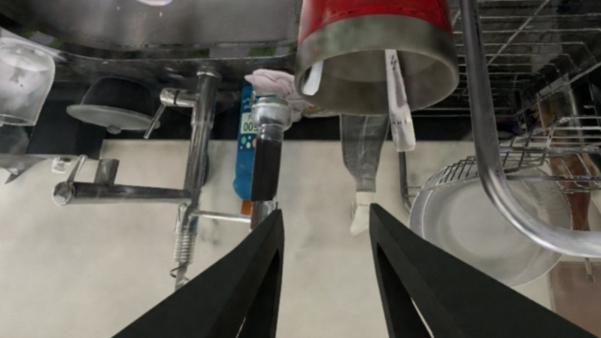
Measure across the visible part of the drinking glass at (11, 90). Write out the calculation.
True span ≈ 13.2 cm
Endpoints: (1, 123), (27, 45)
Span in the image = √((27 − 1)² + (123 − 45)²) = 82 px
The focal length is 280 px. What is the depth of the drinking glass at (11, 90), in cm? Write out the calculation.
Depth = focal length × true span / span in the image = 280 × 13.2 / 82 = 45.1 cm
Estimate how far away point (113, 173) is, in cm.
33.7
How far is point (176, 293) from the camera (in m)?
0.06
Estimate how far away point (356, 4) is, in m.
0.13
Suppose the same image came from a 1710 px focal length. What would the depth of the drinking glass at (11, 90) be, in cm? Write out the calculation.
Depth = focal length × true span / span in the image = 1710 × 13.2 / 82 = 275.3 cm
